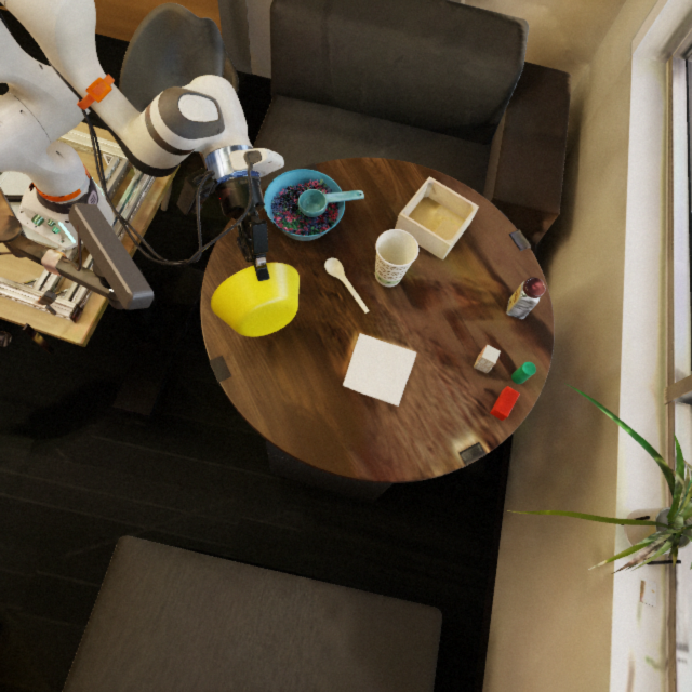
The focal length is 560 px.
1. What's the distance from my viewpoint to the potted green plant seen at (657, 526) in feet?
3.7
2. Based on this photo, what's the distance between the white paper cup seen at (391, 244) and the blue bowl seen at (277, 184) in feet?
0.9
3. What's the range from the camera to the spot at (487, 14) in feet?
6.6
